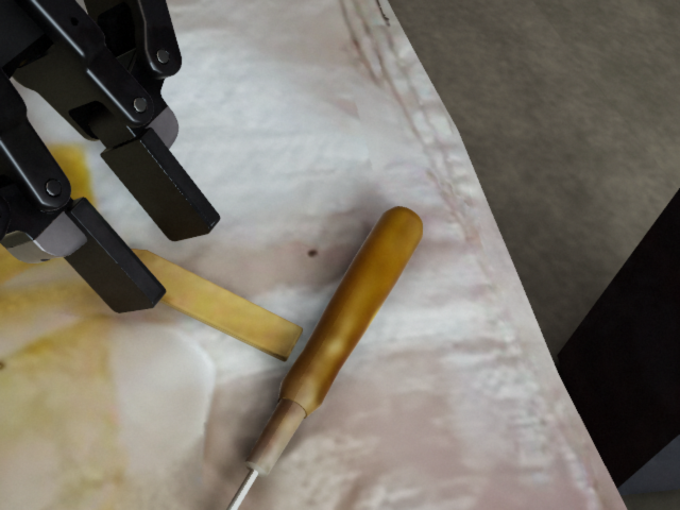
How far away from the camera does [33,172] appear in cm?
21.2

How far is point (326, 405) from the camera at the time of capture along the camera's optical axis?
0.252 meters

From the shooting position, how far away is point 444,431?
253 mm

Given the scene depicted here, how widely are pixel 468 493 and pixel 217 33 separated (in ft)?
0.698

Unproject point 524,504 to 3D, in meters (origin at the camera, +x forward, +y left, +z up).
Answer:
(0.243, -0.055, -0.075)

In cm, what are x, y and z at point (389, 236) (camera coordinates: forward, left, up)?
(27.6, -1.7, 0.6)

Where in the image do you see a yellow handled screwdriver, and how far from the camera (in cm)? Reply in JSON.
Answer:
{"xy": [313, 379], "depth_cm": 24.2}

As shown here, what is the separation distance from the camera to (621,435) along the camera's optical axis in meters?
0.628

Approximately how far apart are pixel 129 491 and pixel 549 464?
4.99 inches

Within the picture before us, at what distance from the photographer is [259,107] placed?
1.076 feet

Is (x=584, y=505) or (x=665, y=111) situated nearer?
(x=584, y=505)

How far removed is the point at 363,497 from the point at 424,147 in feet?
0.492

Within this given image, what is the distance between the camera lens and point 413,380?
0.263 meters

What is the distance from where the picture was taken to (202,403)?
0.246 m

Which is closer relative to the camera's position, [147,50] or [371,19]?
[147,50]

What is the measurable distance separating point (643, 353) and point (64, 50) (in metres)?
0.495

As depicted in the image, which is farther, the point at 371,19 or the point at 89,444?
the point at 371,19

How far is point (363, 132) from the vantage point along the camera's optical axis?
12.94 inches
